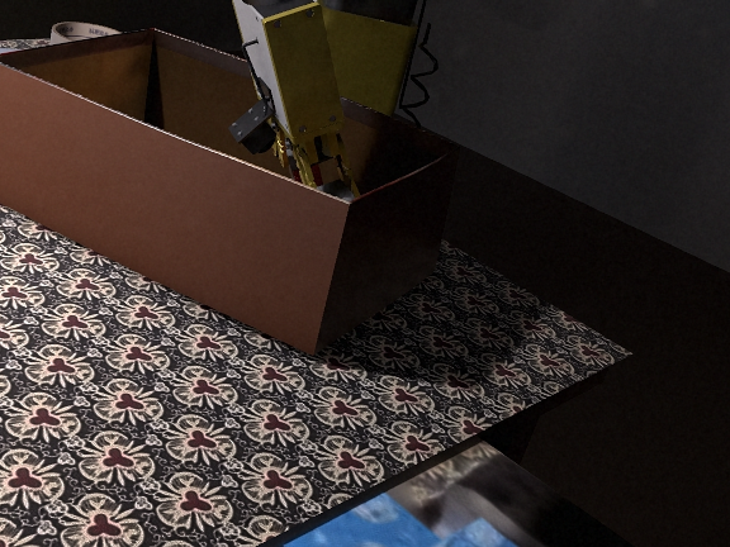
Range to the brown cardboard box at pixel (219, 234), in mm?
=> The brown cardboard box at pixel (219, 234) is at a depth of 639 millimetres.
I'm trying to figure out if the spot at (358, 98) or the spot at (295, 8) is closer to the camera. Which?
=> Of the two, the spot at (358, 98) and the spot at (295, 8), the one nearest the camera is the spot at (295, 8).
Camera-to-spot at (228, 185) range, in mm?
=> From the viewpoint of this photo, the spot at (228, 185) is 624 millimetres away.
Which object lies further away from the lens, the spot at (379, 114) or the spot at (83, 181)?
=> Comparing the spot at (379, 114) with the spot at (83, 181), the object at greater depth is the spot at (379, 114).
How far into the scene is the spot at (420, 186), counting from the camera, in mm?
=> The spot at (420, 186) sits 692 millimetres from the camera.
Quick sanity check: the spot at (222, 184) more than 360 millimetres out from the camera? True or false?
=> True.
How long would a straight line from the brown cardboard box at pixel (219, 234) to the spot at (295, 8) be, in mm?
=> The actual distance between the brown cardboard box at pixel (219, 234) and the spot at (295, 8) is close to 158 millimetres.
